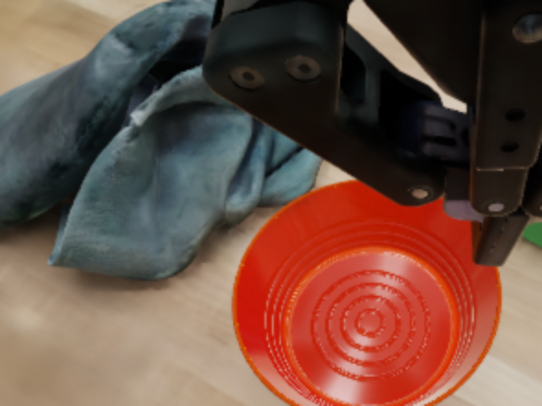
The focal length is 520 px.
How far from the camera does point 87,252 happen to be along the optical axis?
282 mm

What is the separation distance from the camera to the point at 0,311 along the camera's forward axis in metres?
0.317

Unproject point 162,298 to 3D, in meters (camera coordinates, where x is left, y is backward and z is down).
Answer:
(0.056, -0.300, 0.053)

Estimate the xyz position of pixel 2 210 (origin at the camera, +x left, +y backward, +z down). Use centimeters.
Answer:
(13.6, -31.1, 0.6)

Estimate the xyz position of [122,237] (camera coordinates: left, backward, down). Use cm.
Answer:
(7.2, -28.5, 1.9)

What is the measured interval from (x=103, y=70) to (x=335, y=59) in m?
0.213

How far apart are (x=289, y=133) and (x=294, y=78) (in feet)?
0.048

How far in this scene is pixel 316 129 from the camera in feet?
0.326

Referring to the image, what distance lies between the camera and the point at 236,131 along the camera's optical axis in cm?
30.0

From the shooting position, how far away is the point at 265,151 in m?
0.320

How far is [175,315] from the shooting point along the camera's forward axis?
11.53 inches

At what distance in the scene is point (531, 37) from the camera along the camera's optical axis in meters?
0.067

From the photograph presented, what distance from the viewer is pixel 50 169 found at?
0.284 metres

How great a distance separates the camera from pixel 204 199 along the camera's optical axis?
29.1cm
